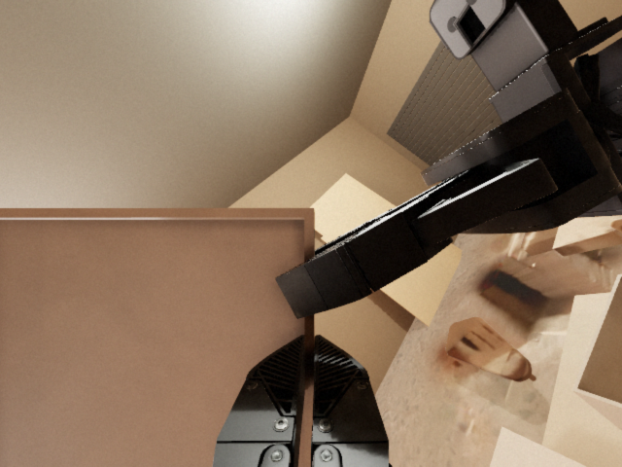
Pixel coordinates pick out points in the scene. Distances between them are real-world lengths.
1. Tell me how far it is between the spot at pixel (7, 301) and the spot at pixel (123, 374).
Just about 9.1 cm.
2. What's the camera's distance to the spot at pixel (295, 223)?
It's 14.5 cm away.
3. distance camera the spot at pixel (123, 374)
15.0 cm from the camera.
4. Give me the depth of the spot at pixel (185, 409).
14.8 cm.
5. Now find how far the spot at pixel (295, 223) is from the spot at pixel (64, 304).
Somewhere around 16.2 cm.
